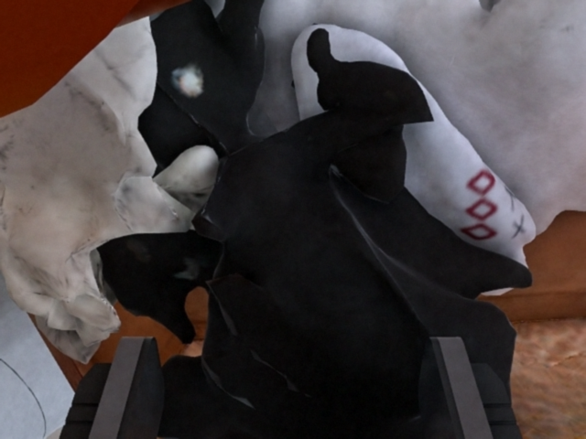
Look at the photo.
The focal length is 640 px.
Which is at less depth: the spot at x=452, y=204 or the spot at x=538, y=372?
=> spot at x=452, y=204
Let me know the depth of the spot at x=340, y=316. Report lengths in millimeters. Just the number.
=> 160
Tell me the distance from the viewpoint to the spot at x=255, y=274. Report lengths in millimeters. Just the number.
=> 159
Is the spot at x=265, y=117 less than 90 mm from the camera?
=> No.
